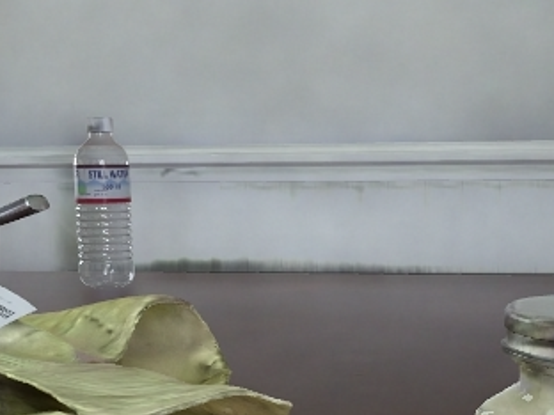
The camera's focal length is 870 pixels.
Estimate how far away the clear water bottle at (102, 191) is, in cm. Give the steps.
Real size ≈ 17.9 cm
Edges: (100, 131), (106, 287)
Size in the image = √((106 − 100)² + (287 − 131)²) = 156 px
Distance = focal length × real size ÷ size in the image = 870 × 17.9 ÷ 156 = 99.8 cm
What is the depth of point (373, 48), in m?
1.111
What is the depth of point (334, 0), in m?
1.109
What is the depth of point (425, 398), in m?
0.522
